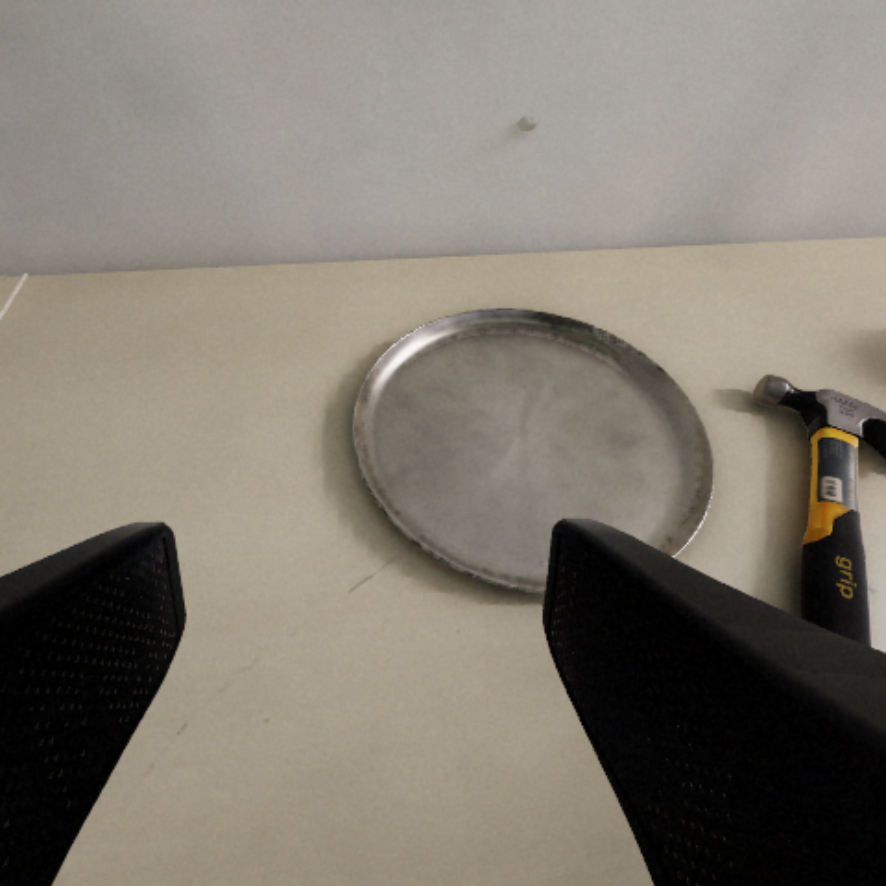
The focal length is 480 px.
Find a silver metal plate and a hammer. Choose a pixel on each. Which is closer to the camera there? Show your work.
Silver metal plate: pixel (514, 458), depth ~ 35.6 cm
Hammer: pixel (835, 532), depth ~ 29.7 cm
Comparison: 29.7 < 35.6
Closer to the camera: hammer
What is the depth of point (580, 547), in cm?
6.8
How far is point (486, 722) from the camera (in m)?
0.258
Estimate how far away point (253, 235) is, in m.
0.479
